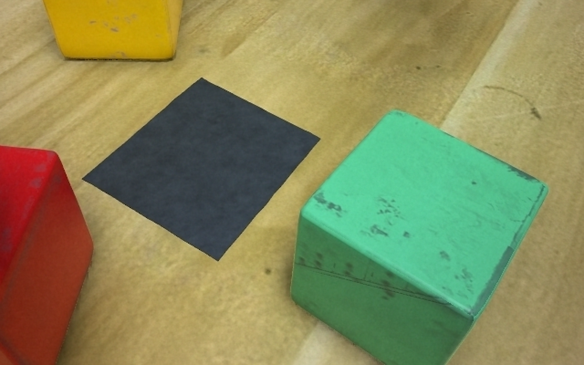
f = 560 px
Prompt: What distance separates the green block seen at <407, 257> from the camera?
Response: Approximately 10.7 centimetres.

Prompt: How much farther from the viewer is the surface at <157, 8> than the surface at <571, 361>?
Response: Approximately 4.5 centimetres.

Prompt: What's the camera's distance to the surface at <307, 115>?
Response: Approximately 18.8 centimetres.

